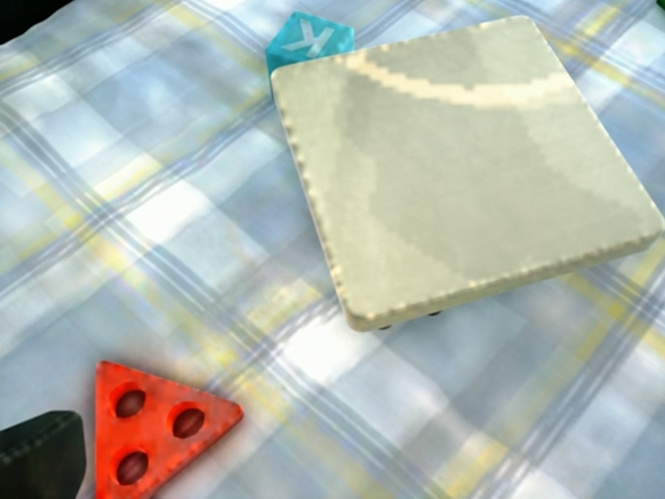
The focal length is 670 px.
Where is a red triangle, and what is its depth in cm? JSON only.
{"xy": [162, 408], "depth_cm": 22.3}
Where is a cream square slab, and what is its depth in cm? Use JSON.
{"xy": [382, 167], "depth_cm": 22.7}
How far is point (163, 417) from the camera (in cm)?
22.1
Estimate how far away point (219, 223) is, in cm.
27.1
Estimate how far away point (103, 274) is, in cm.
25.7
